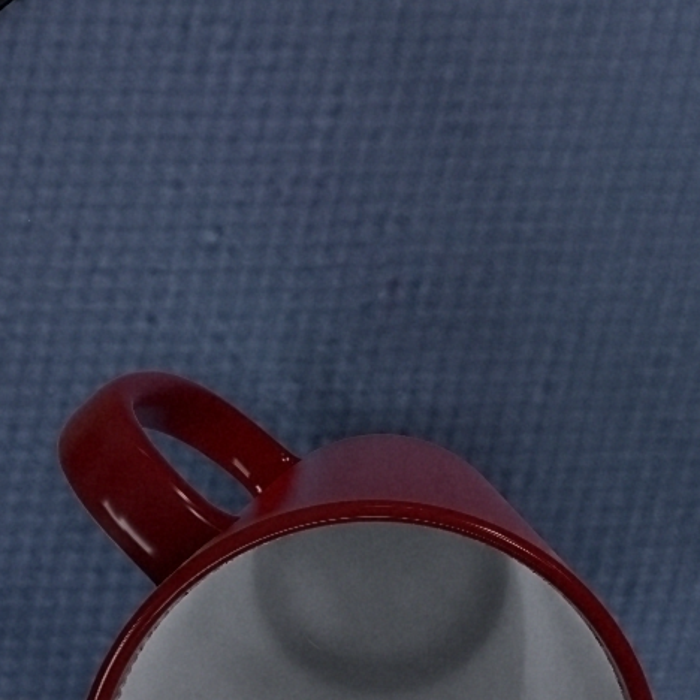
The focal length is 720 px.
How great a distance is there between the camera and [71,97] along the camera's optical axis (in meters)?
0.179

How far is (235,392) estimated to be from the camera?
176mm

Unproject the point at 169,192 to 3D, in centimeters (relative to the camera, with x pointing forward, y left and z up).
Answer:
(17.7, 4.1, 3.6)

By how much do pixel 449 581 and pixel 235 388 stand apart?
0.227 ft

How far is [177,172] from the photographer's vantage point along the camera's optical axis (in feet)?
0.581

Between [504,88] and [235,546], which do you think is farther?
[504,88]

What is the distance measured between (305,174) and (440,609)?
0.108 meters

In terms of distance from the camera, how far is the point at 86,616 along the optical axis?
0.584ft

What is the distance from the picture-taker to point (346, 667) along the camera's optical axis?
169 mm

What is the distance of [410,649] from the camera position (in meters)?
0.170

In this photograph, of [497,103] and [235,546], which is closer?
[235,546]

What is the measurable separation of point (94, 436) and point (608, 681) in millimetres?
74

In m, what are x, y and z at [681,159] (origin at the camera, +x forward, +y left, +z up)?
(0.170, -0.079, 0.045)

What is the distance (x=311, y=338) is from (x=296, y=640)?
0.237 feet

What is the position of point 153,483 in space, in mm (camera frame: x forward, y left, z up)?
(92, 24, -17)

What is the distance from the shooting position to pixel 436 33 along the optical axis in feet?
0.570

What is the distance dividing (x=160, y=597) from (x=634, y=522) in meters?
0.129

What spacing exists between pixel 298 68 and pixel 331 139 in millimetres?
18

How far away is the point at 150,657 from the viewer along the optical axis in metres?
0.094

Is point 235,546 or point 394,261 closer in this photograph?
point 235,546

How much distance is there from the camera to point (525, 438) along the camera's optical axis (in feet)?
0.565
